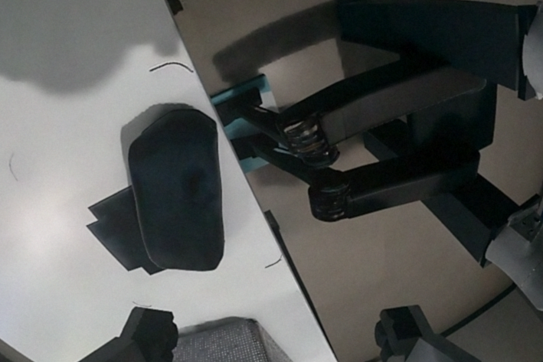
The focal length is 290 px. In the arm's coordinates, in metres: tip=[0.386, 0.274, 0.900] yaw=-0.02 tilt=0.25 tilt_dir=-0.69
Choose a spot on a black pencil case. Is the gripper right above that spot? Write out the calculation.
Black pencil case: pixel (178, 185)
Where the gripper would land: (214, 51)
Gap right in the picture ~ -0.055 m
Gap up in the picture ~ -0.046 m
Picture right, in the arm's axes = (cos(yaw), sin(yaw)) = (cos(-0.02), sin(-0.02)) = (1.000, -0.020)
Picture up, in the arm's axes = (-sin(yaw), cos(yaw)) = (0.020, 1.000)
Move = gap right * picture right + gap up * picture up = -0.055 * (1.000, -0.020) + (-0.046) * (0.020, 1.000) = (-0.056, -0.045) m
Goal = tip + move = (0.386, 0.274) + (-0.056, -0.045) = (0.330, 0.229) m
Distance to move = sqrt((-0.056)**2 + (-0.045)**2) = 0.072 m
Lined up (within 0.02 m)? 0.072 >= 0.02, so no
